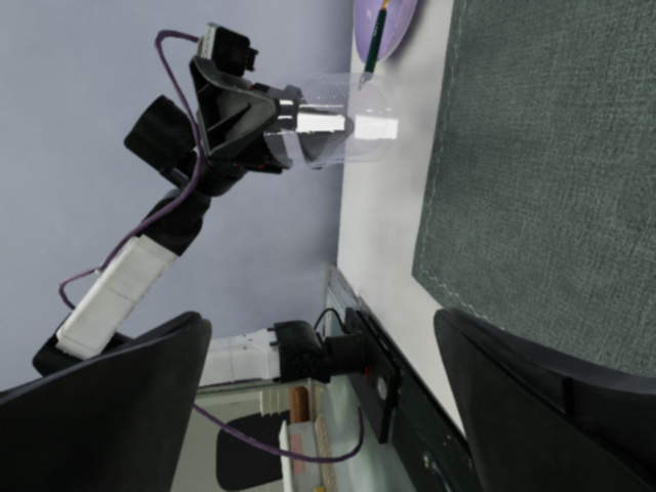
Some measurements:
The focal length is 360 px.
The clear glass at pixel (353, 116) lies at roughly 26 centimetres from the camera.
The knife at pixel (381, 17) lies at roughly 47 centimetres from the camera.
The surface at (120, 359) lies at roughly 9 centimetres from the camera.
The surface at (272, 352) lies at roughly 52 centimetres from the camera.
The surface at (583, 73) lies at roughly 23 centimetres from the camera.
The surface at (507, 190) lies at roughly 30 centimetres from the camera.
